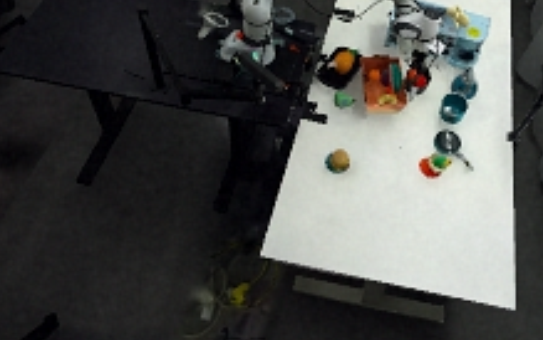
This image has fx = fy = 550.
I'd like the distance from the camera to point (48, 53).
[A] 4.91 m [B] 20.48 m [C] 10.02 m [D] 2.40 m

D

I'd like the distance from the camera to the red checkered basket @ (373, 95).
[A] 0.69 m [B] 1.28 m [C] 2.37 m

C

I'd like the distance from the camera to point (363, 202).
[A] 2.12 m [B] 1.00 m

A

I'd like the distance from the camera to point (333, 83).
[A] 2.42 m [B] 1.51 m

A

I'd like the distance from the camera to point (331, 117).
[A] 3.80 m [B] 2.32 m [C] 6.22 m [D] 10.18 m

B

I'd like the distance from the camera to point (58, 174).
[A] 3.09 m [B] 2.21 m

A

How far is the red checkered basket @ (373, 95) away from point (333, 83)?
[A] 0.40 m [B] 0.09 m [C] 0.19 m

C

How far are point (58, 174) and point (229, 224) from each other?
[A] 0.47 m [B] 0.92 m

B

